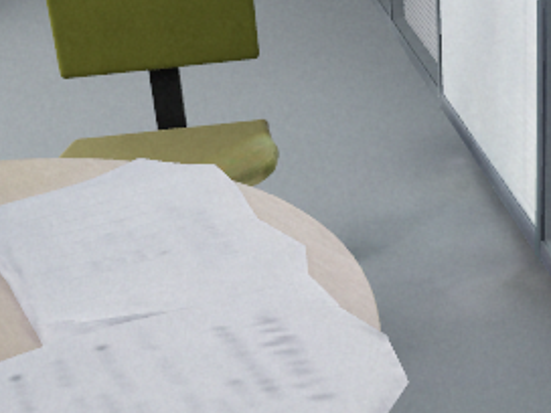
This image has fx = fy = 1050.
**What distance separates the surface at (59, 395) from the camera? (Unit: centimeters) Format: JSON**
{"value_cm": 72.3}

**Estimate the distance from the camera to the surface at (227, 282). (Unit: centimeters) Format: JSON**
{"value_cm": 85.3}

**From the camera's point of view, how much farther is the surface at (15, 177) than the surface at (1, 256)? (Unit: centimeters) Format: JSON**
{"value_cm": 19.0}

